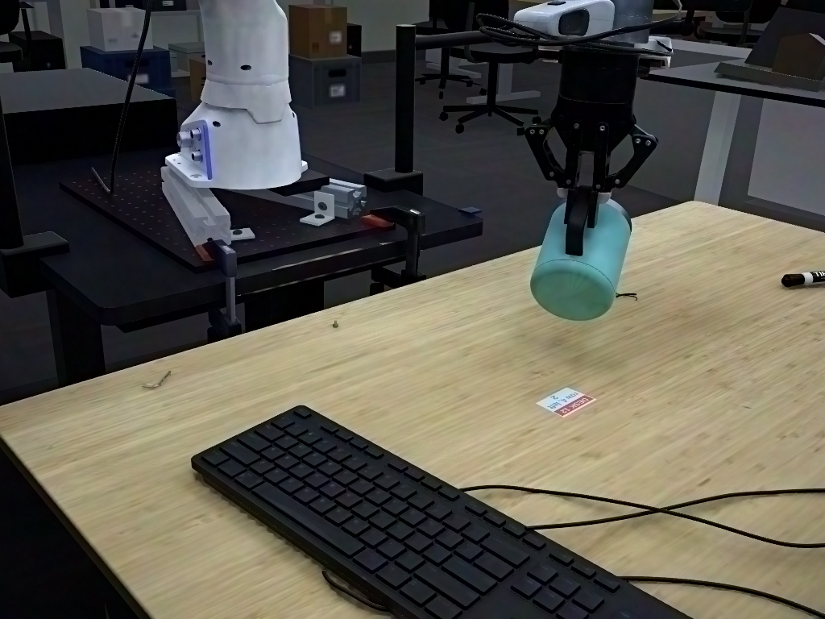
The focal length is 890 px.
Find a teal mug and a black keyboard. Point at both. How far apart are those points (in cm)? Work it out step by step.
Teal mug: pixel (589, 282), depth ≈ 91.5 cm
Black keyboard: pixel (358, 494), depth ≈ 70.7 cm
Gap in the image plane ≈ 28.5 cm
Depth gap = 91.5 - 70.7 = 20.8 cm
Total distance = sqrt(gap in the image plane^2 + depth gap^2) = sqrt(28.5^2 + 20.8^2) = 35.3 cm
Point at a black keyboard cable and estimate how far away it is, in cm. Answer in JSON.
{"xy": [701, 520], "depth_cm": 68.4}
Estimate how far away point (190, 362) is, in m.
0.966
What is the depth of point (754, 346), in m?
1.029
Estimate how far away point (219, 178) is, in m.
1.205
